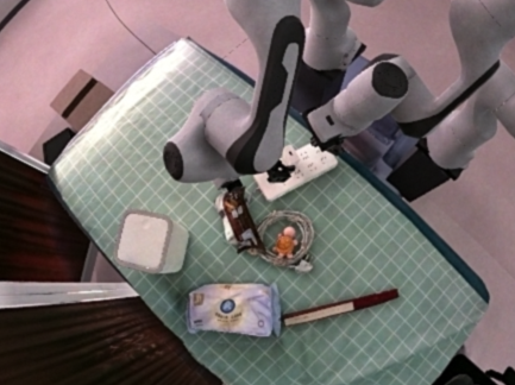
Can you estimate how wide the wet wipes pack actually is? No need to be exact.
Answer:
13 centimetres
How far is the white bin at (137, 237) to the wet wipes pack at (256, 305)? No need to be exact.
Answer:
34 centimetres
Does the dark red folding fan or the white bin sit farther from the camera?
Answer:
The dark red folding fan
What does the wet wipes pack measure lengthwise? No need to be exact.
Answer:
25 centimetres
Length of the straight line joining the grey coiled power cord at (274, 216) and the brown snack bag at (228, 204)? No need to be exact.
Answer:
13 centimetres
